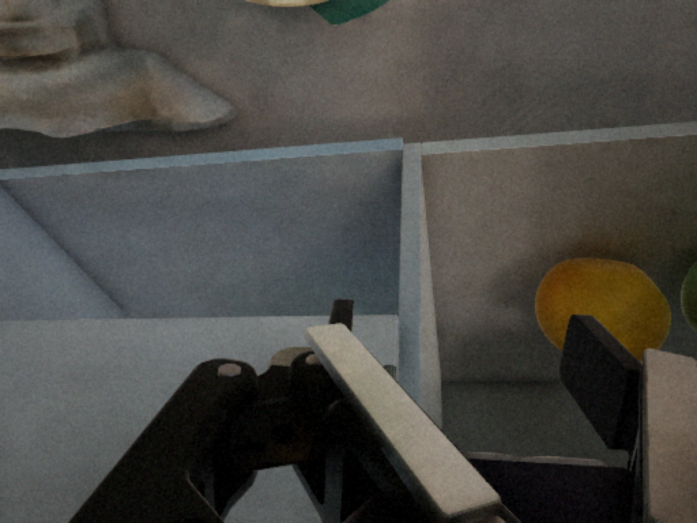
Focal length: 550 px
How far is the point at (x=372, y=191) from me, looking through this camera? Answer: The camera is 30.2 centimetres from the point at (x=372, y=191).
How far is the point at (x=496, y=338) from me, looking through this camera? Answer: The camera is 42.0 centimetres from the point at (x=496, y=338).
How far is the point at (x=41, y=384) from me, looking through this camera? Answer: The camera is 21.8 centimetres from the point at (x=41, y=384).
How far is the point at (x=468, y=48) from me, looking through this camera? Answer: The camera is 31.3 centimetres from the point at (x=468, y=48).
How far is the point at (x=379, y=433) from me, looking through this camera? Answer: The camera is 8.6 centimetres from the point at (x=379, y=433).
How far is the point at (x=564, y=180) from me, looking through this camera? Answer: The camera is 28.0 centimetres from the point at (x=564, y=180).
